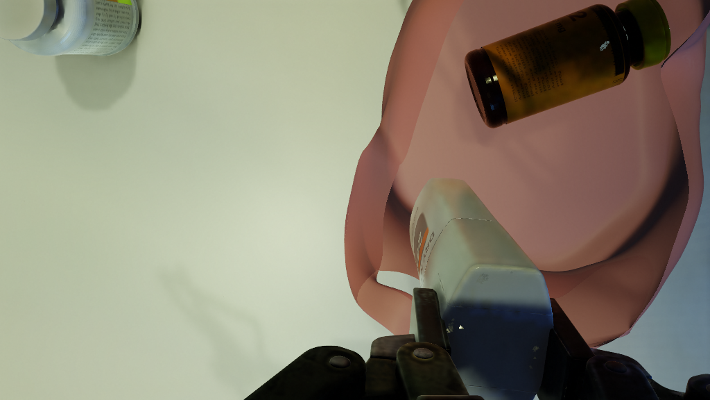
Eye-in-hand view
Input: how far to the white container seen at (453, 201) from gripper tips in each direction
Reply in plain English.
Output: Shift 0.3 centimetres to the left, 2.6 centimetres up and 4.6 centimetres forward.
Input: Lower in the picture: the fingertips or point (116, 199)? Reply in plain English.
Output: In the picture, the fingertips appear lower than point (116, 199).
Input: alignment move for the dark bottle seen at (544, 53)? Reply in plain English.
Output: 6.1 centimetres to the right and 8.1 centimetres up, roughly.
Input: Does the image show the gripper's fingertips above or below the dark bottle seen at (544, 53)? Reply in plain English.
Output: The gripper's fingertips appear below the dark bottle seen at (544, 53) in the image.
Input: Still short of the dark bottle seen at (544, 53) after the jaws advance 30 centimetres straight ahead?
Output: no
